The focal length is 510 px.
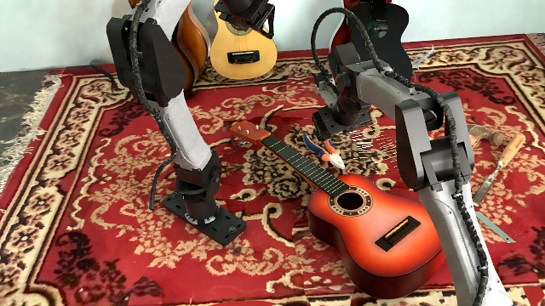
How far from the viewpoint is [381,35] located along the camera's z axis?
138.3cm

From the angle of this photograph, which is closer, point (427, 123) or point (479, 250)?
point (479, 250)

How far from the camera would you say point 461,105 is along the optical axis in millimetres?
730

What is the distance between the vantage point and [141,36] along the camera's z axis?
2.468 ft

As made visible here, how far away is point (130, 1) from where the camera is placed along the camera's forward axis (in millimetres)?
1420

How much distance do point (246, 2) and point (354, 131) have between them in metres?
0.463

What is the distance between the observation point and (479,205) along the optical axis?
105.8cm

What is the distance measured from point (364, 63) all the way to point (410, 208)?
0.290m

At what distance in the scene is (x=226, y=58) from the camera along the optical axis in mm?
1471

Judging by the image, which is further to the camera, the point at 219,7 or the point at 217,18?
the point at 217,18

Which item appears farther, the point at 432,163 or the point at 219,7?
the point at 219,7

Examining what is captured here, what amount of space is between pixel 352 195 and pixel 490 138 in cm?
36.9

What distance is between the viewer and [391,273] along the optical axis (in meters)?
0.865

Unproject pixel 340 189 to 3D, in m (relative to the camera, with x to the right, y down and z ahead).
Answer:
(0.135, 0.072, 1.022)

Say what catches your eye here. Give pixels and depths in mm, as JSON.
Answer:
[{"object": "flat metal strip", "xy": [501, 234], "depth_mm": 994}, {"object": "wood handled chisel", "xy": [501, 162], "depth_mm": 1129}, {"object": "small orange red guitar", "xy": [392, 232], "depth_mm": 921}]

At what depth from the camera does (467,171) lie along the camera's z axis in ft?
2.374

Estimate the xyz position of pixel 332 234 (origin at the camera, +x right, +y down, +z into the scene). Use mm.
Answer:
(115, 155, 977)

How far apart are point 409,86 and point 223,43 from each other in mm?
794
